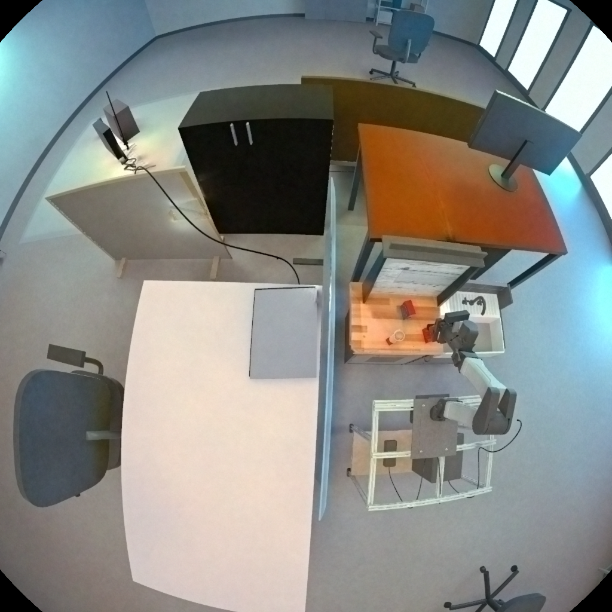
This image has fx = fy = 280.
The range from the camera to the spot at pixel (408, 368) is 155 centimetres.
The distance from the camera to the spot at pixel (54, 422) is 56 centimetres.
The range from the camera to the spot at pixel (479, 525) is 118 centimetres.
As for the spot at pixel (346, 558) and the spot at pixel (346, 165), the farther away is the spot at pixel (346, 165).
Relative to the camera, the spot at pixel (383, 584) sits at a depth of 108 centimetres.
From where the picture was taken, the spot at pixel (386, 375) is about 154 centimetres away.
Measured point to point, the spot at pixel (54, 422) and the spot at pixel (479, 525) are 231 centimetres apart.
